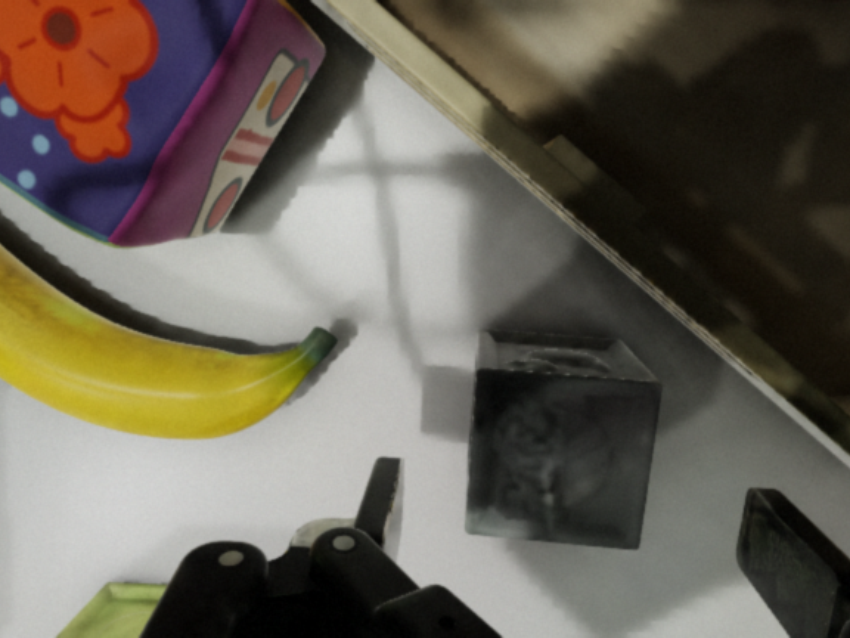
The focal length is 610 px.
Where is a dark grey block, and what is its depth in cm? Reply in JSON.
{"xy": [592, 403], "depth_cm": 17.9}
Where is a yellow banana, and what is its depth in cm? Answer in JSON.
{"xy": [90, 369], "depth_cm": 20.4}
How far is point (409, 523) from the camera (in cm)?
24.8
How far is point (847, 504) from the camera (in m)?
0.23
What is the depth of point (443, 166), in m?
0.22
